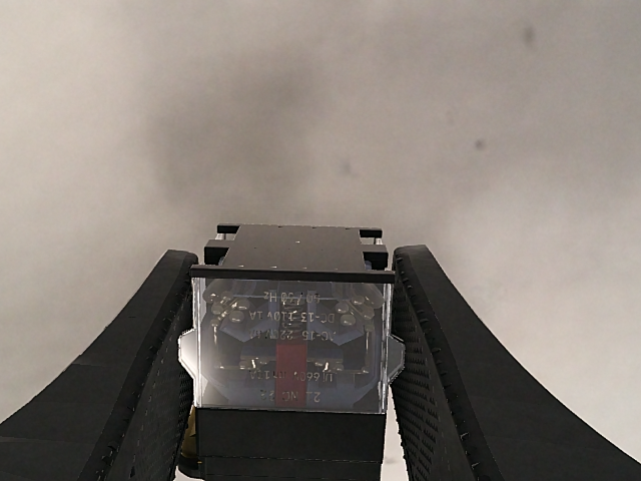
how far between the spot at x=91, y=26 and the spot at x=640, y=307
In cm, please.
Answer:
15.2
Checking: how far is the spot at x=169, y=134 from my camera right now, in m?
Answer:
0.151
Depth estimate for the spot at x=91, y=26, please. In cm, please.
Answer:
14.0
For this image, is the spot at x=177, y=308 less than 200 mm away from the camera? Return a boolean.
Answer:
True
